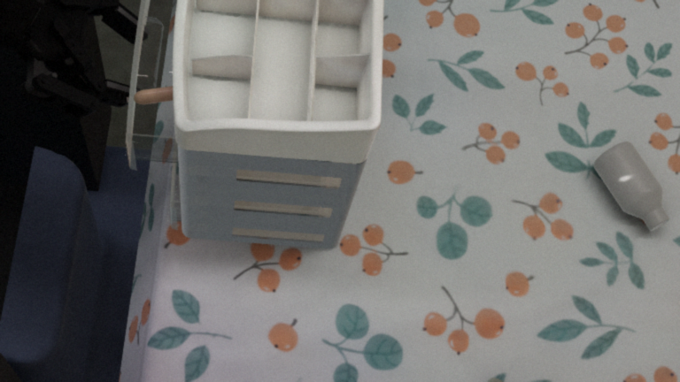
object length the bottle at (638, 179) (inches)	3.5
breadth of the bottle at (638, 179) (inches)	1.7
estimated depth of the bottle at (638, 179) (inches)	38.6
